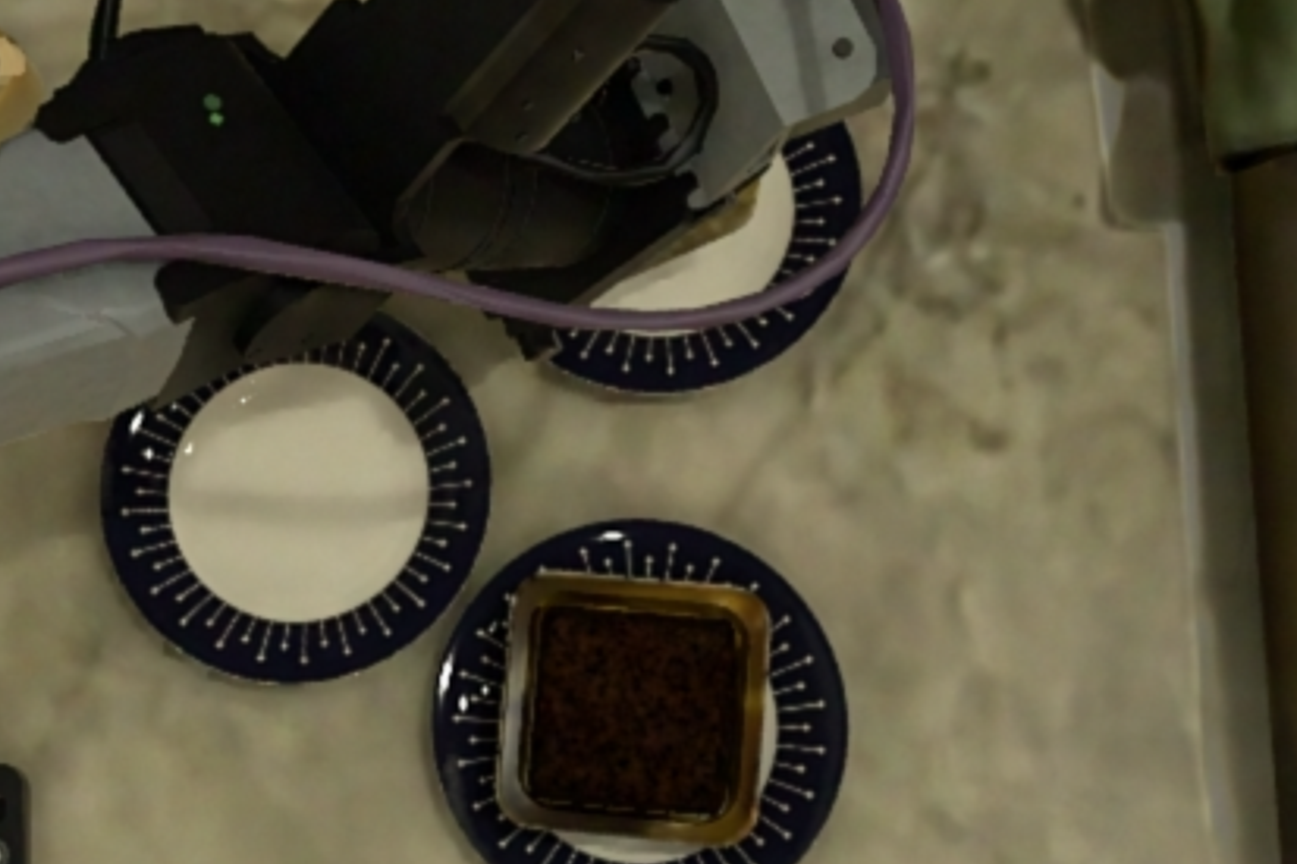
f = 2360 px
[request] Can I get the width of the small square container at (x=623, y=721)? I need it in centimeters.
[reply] 9.1 centimetres
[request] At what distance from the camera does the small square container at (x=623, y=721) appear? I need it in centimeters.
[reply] 84.3 centimetres
